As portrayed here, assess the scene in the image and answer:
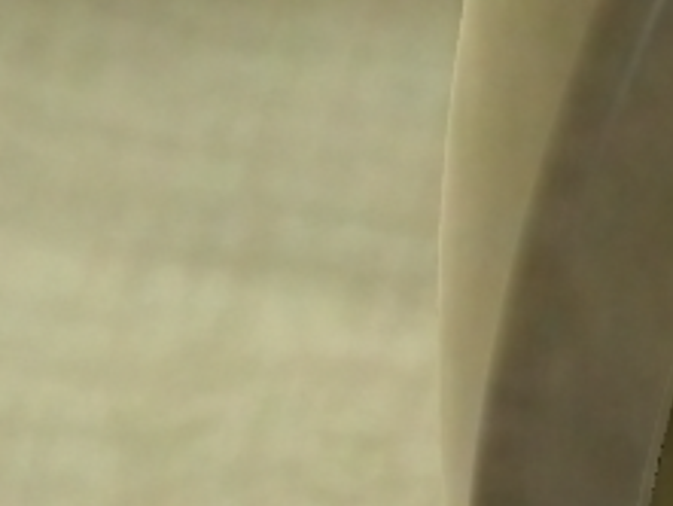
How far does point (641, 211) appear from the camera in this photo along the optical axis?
91 mm

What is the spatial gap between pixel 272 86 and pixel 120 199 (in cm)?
2.5

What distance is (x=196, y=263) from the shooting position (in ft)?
0.834

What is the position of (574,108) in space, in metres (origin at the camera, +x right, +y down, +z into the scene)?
(0.011, -0.007, 0.089)

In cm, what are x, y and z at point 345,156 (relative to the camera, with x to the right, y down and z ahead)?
(0.1, -1.2, 24.6)

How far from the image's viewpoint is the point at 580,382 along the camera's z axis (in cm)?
9.7

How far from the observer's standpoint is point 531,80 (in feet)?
0.319

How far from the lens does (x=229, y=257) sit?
0.834ft

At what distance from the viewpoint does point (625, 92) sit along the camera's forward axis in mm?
87

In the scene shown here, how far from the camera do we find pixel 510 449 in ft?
0.328

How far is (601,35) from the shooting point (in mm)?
87

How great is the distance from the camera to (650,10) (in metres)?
0.084

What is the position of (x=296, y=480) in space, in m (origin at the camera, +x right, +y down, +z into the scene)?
(-0.006, 0.033, 0.281)
